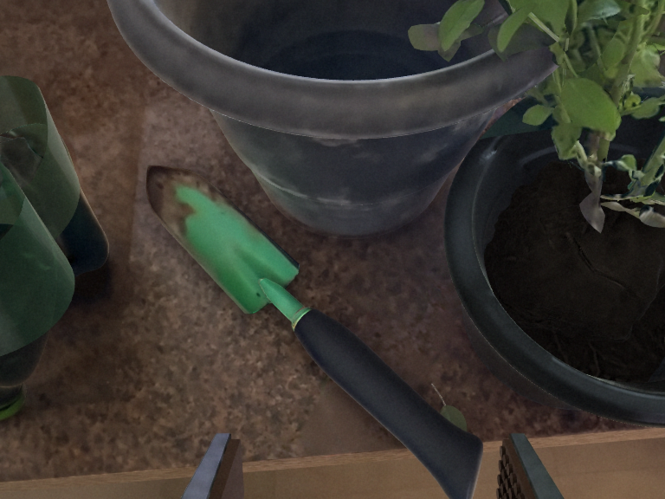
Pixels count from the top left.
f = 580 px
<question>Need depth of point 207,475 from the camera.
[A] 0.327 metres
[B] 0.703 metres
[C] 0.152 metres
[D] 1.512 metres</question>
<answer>[C] 0.152 metres</answer>
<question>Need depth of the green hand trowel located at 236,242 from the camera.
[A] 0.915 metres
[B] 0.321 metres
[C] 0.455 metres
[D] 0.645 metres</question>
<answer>[C] 0.455 metres</answer>
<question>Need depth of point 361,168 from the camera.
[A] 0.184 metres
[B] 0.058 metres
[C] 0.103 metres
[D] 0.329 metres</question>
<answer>[D] 0.329 metres</answer>
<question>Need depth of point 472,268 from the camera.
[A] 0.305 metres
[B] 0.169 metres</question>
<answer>[A] 0.305 metres</answer>
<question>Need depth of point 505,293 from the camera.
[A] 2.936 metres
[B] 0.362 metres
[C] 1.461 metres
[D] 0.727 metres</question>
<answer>[B] 0.362 metres</answer>
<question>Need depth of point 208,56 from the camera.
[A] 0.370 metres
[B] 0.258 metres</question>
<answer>[B] 0.258 metres</answer>
